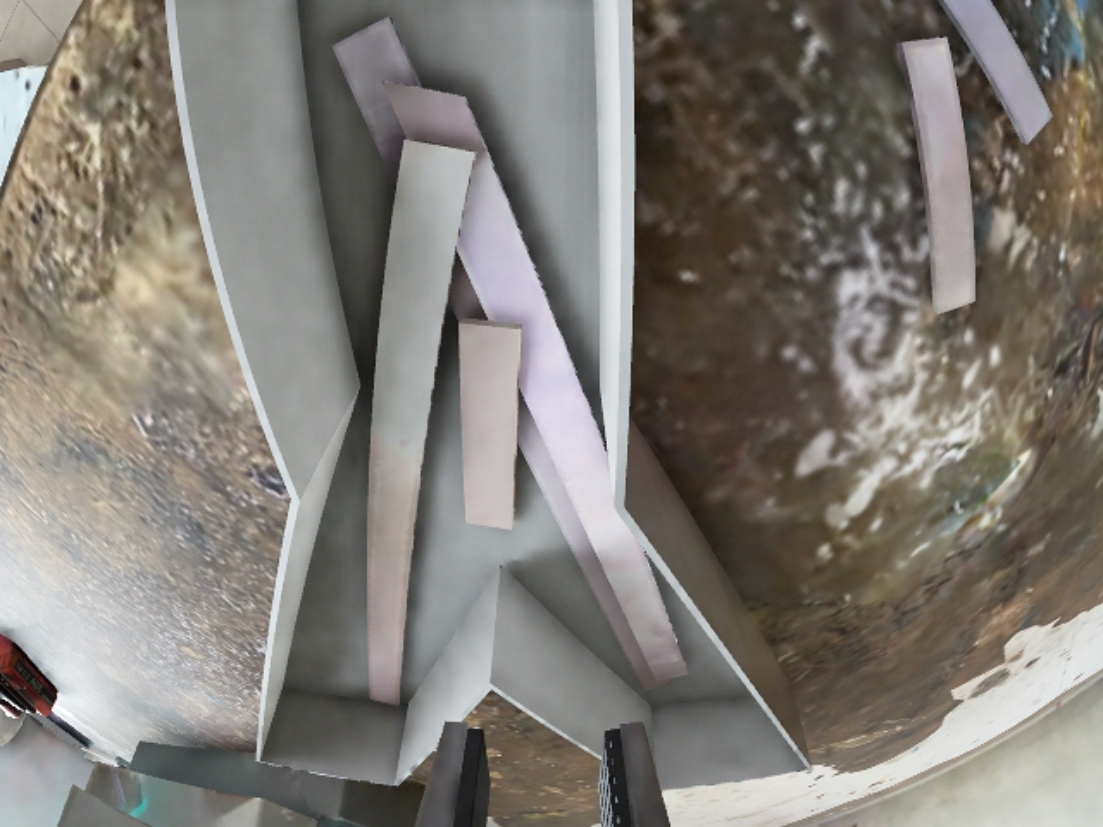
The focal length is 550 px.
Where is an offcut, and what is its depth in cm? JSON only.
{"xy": [479, 350], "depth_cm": 13.6}
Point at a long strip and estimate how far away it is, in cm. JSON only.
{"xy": [405, 348], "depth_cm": 13.6}
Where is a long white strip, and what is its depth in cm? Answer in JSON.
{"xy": [373, 49], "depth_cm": 9.9}
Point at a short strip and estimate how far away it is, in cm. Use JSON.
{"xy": [936, 140], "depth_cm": 10.7}
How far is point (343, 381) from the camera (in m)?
0.139
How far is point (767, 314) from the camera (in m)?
0.141
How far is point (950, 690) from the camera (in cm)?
29.3
